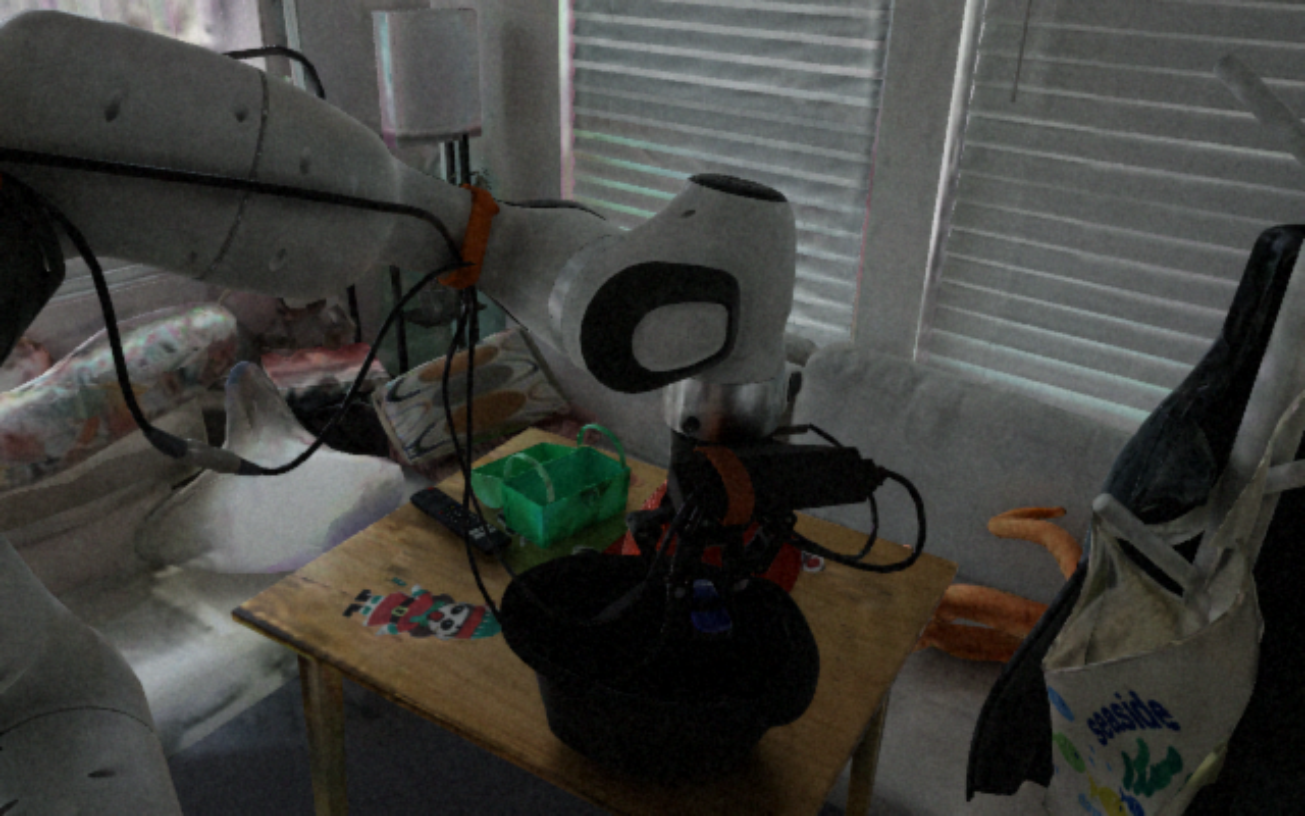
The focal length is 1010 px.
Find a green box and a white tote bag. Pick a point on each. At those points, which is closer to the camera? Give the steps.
Green box: at (539, 492), depth ≈ 120.0 cm
White tote bag: at (1122, 645), depth ≈ 80.4 cm
Comparison: 80.4 < 120.0
Answer: white tote bag
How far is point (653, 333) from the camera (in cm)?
62.1
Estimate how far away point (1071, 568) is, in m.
1.641
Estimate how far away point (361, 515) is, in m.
1.923
